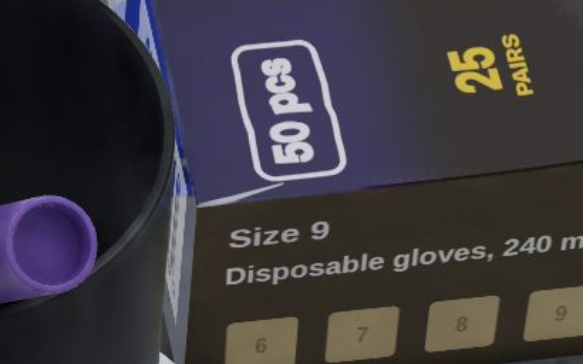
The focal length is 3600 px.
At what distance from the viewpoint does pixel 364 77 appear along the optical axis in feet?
2.250

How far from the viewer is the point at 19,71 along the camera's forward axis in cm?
61.0

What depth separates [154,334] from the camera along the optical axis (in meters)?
0.590

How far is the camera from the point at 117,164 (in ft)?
1.985

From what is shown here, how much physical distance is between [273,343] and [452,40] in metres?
0.068

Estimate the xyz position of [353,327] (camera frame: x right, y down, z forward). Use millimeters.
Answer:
(12, 28, 698)

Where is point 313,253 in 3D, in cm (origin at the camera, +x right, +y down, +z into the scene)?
(0.4, 1.4, 67.9)

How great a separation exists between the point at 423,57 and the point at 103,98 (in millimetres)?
107

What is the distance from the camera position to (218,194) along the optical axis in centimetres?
66.5

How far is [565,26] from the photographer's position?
2.284ft

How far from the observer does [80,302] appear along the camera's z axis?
55.3 cm

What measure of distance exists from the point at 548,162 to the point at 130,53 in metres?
0.117

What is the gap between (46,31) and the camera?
1.970 ft

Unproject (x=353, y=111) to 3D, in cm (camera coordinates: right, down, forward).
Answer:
(1.2, -1.3, 68.1)

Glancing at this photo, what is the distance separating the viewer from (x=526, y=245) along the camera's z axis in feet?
2.261
